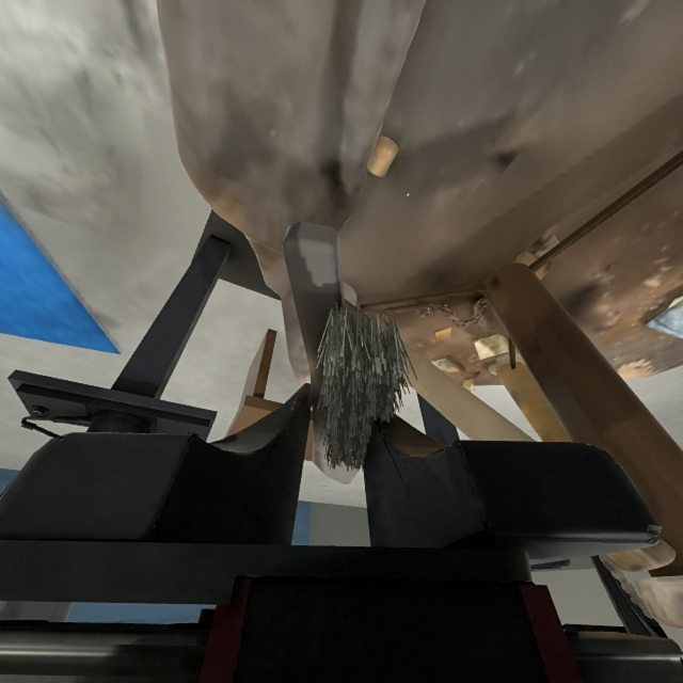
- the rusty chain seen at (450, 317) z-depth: 0.26 m
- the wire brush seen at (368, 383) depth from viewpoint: 0.08 m
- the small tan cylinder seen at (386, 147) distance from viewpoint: 0.16 m
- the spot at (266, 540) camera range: 0.07 m
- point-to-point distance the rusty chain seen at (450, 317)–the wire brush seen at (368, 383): 0.21 m
